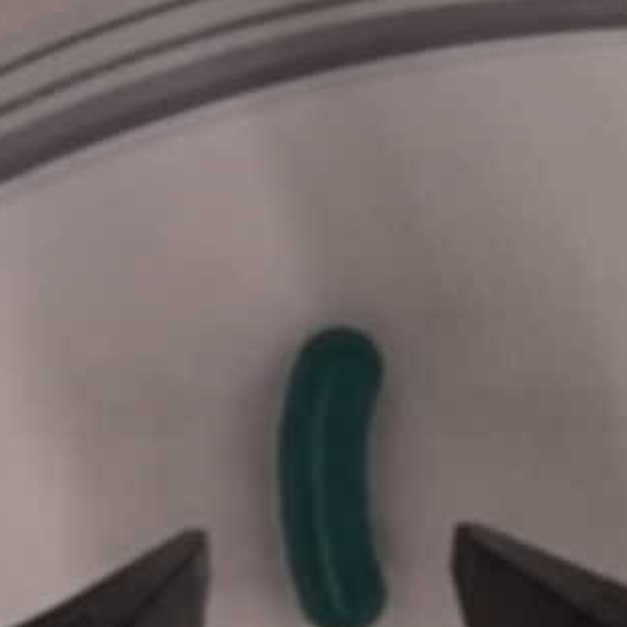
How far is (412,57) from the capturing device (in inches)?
7.05

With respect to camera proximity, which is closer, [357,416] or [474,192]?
[357,416]

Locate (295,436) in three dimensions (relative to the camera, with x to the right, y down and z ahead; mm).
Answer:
(-4, 27, 132)

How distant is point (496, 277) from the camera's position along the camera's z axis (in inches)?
6.47

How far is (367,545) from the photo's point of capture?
12.8 cm

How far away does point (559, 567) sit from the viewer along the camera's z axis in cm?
7.5

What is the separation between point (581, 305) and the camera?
6.45 inches

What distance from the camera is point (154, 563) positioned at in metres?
0.080

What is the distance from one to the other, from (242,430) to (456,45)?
0.458ft

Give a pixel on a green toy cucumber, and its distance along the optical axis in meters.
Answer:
[315, 484], 0.128 meters

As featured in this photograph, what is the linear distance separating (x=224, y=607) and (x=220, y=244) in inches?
3.83

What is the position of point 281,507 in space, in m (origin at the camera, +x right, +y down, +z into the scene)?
(-0.007, 0.044, 0.132)

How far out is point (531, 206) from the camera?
0.556 feet

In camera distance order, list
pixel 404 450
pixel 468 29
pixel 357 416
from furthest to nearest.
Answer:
pixel 468 29, pixel 404 450, pixel 357 416

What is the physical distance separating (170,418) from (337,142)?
9.1cm

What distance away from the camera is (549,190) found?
0.171m
